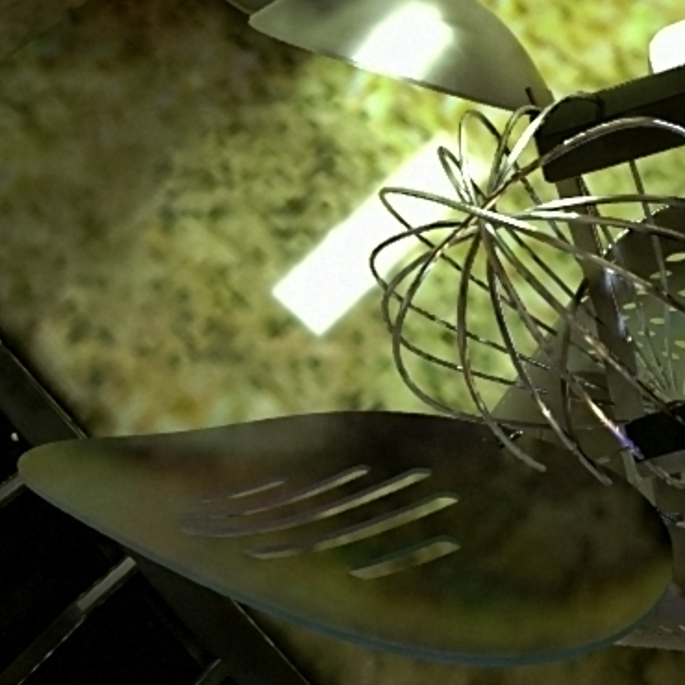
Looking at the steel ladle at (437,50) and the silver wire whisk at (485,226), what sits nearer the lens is the silver wire whisk.
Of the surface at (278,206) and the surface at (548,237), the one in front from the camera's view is the surface at (548,237).
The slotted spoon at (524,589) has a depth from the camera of five inches.
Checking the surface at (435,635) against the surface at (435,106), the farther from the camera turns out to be the surface at (435,106).
